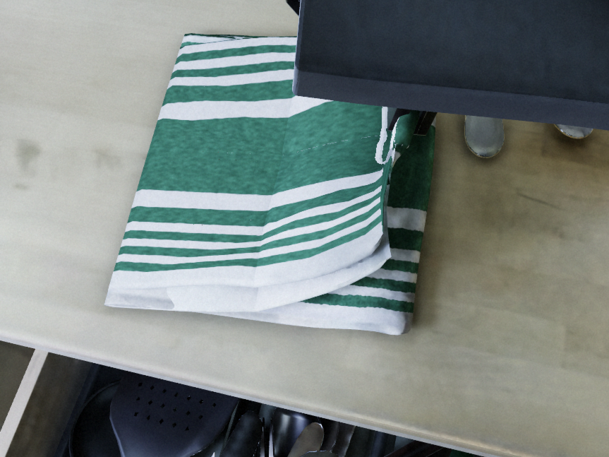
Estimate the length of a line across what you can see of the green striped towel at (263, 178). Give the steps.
Real size ≈ 16.3 cm
Edge pixels: (144, 163), (428, 200)
Apparent size = √((428 - 144)² + (200 - 163)²) = 286 px
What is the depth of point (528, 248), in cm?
32.5
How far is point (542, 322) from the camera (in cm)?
30.9
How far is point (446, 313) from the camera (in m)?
0.31
